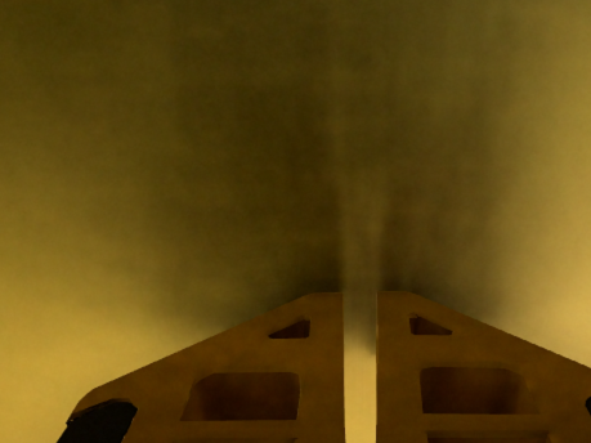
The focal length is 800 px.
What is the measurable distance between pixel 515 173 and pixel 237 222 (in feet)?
0.114

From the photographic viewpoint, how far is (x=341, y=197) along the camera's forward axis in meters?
0.098

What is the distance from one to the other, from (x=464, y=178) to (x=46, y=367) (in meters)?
0.061

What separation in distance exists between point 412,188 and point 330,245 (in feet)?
0.043

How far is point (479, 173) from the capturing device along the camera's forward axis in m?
0.095

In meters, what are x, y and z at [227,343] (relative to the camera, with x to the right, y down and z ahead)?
(-0.007, 0.013, 0.088)

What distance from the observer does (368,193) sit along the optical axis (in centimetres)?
9.8

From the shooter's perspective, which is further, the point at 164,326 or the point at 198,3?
the point at 164,326

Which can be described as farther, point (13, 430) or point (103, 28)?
point (13, 430)

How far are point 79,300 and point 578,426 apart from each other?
65 millimetres

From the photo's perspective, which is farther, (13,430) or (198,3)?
(13,430)

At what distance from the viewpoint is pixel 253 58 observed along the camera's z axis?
0.090 meters

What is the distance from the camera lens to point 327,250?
0.102 meters

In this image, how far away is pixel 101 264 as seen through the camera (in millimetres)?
103

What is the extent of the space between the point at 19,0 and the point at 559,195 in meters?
0.065

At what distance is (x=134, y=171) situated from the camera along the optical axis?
97mm

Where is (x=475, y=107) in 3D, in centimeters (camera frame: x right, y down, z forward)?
(2.1, -1.3, 9.1)

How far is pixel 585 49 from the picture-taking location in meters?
0.087

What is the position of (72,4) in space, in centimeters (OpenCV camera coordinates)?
(-2.3, -2.3, 8.7)

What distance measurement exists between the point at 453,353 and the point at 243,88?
0.123ft

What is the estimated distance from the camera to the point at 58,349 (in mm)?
110
